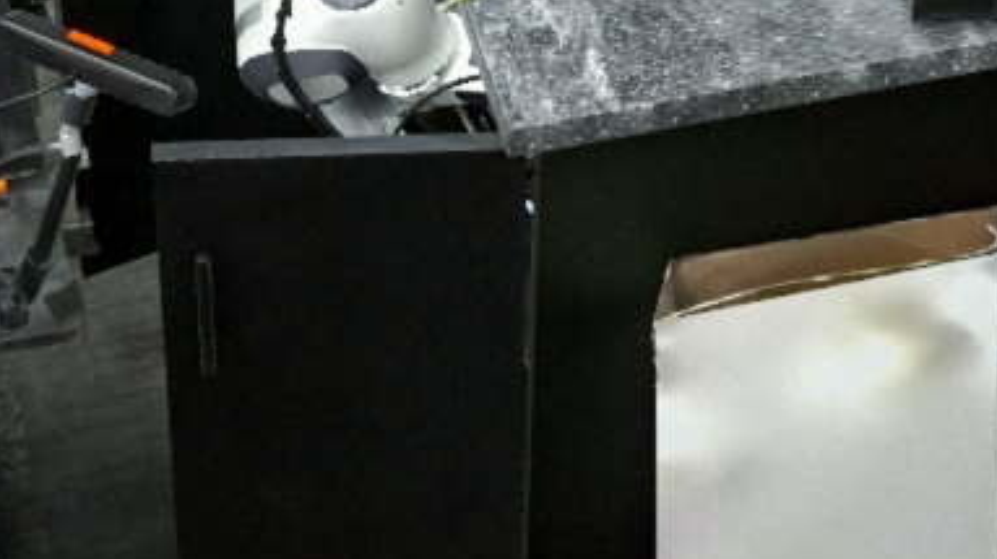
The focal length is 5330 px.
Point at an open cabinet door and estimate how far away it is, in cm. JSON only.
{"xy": [376, 438], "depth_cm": 467.8}
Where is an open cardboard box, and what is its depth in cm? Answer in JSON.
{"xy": [891, 505], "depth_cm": 470.5}
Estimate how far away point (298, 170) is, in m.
4.406
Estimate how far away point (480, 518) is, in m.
4.771
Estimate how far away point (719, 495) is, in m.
4.651
